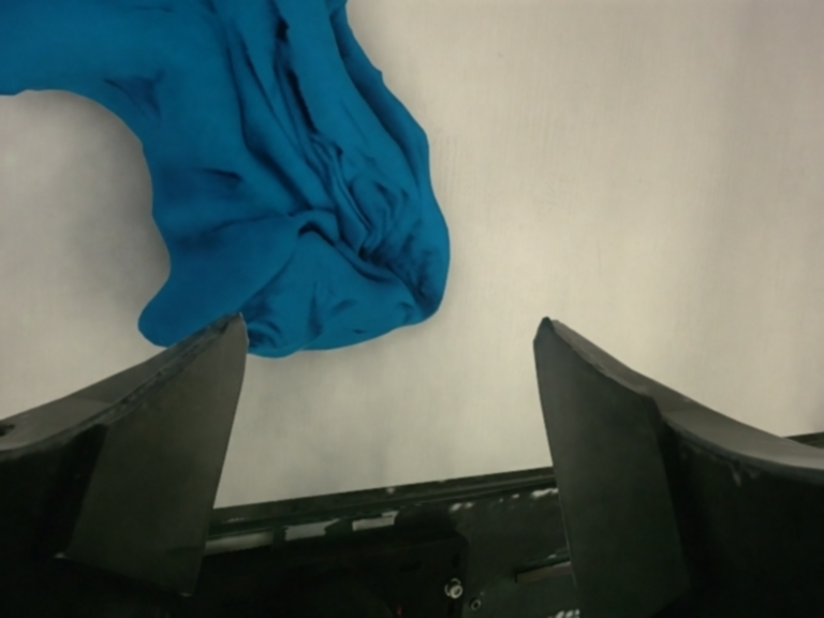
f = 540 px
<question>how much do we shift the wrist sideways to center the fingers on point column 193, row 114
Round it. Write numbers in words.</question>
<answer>Left: eight centimetres.</answer>
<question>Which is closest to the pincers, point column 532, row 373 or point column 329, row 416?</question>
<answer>Point column 329, row 416.</answer>
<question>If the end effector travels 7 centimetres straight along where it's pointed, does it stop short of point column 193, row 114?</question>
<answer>Yes.</answer>
